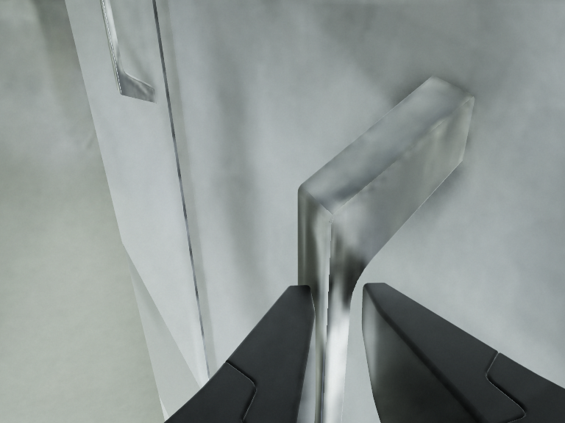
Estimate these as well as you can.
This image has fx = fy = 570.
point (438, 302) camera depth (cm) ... 12.3
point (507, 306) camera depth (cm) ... 10.4
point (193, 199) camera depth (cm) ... 48.3
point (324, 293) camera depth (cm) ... 10.4
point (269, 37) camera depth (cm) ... 15.4
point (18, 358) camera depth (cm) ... 113.5
